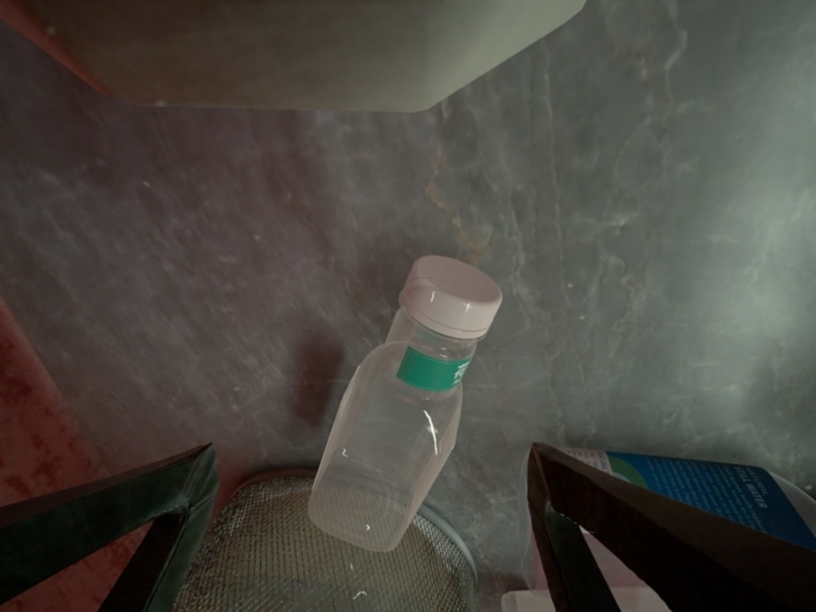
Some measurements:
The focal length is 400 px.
How far would my fingertips travel in a straight line to get to the clear plastic bottle at (x=405, y=411)?
About 7.4 centimetres.
From the end effector's own viewpoint, up or down to point at the grey bin at (x=466, y=600)?
Down.
so is the grey bin at (x=466, y=600) left of the tool tip or what
No.
what's the side-to-side gap from the fingers to point (x=543, y=222)
6.8 centimetres to the right.
How far does point (x=806, y=80) sit from the gripper fingertips?
About 19.1 centimetres.
Teleop check — nudging the hand 20 centimetres forward, would it still be short of the grey bin at (x=466, y=600)?
No.
The gripper needs to line up with point (x=578, y=143); what side-to-side move does that take?
7.7 centimetres to the right.
From the hand camera, give point (x=578, y=143)'s vertical offset from the gripper centerline.
8.8 centimetres up.
